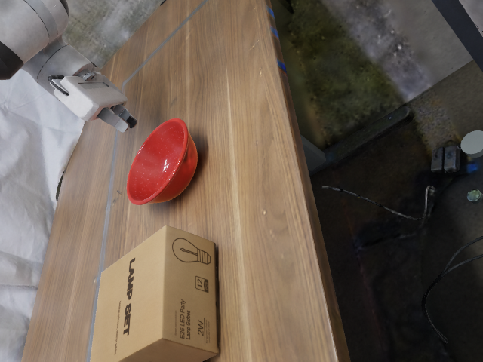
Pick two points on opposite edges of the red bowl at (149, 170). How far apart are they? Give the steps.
Actual size ~ 14.5 cm
Edge pixels: (138, 204), (188, 130)
Size in the image = sqrt((188 - 138)**2 + (204 - 130)**2) = 89 px
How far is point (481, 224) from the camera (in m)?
1.301
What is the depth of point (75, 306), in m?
0.894
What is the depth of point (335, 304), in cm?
50.2
